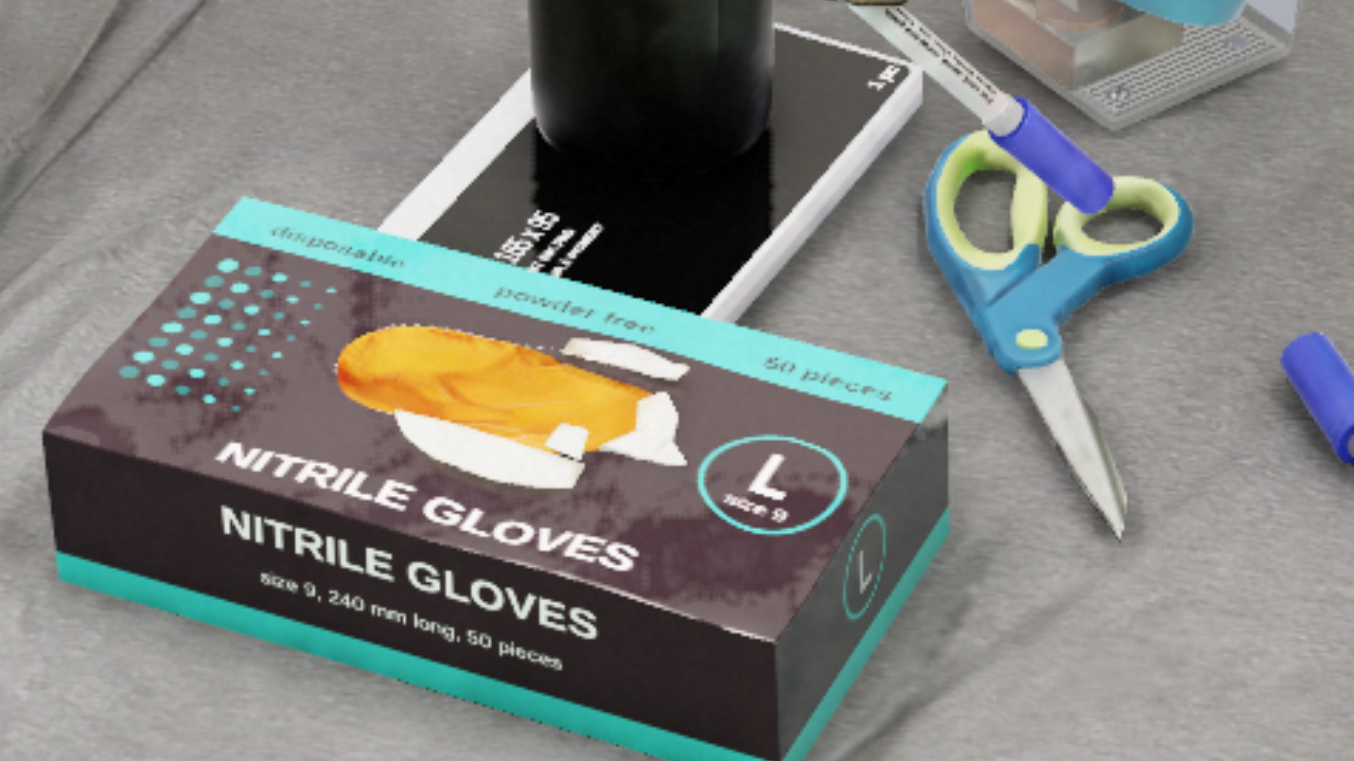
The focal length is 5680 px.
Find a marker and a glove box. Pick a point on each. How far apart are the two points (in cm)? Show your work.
Marker: pixel (969, 83), depth: about 167.0 cm
Glove box: pixel (395, 415), depth: about 169.1 cm
Gap across the image: about 19.6 cm
Depth gap = 169.1 - 167.0 = 2.1 cm
Total distance = sqrt(gap across the image^2 + depth gap^2) = sqrt(19.6^2 + 2.1^2) = 19.7 cm
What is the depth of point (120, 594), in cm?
171.8
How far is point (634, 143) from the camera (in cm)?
184.5
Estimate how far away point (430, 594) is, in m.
1.66
